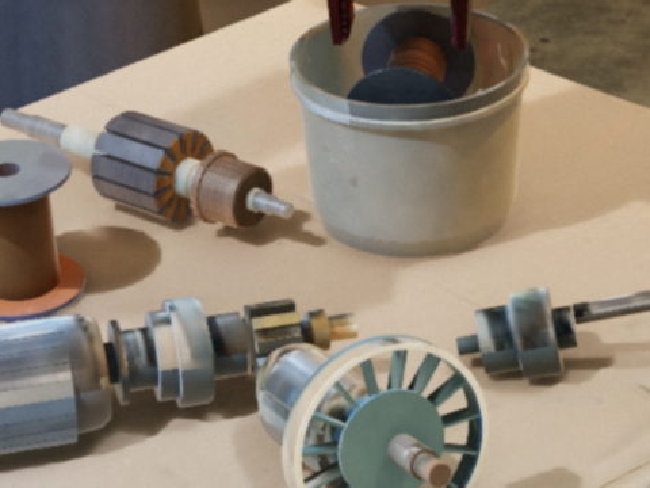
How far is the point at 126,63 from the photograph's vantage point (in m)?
1.609

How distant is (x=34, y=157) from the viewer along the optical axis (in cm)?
101.7

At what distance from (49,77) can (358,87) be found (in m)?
0.632

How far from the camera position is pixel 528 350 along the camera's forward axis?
0.940m

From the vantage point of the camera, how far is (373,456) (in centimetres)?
83.8

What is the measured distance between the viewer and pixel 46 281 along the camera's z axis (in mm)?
1026

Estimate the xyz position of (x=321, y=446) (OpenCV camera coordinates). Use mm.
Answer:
(-1, 76, 834)

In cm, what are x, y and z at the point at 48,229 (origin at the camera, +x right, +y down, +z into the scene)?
(-12.7, -0.7, 101.7)

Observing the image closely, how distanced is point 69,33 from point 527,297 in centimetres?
71.9

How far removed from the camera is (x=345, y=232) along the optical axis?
1053 mm

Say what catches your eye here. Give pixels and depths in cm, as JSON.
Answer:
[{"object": "metal shaft", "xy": [505, 346], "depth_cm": 94.5}, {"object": "long armature", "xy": [56, 388], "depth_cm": 90.3}, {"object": "grey motor rotor", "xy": [161, 187], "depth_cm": 106.6}]

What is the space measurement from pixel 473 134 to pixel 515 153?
42mm

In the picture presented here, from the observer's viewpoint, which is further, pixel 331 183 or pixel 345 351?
pixel 331 183

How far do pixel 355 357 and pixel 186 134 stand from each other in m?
0.275

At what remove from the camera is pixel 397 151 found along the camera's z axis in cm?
101.3

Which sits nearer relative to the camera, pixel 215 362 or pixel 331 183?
pixel 215 362

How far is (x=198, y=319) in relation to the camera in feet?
3.041
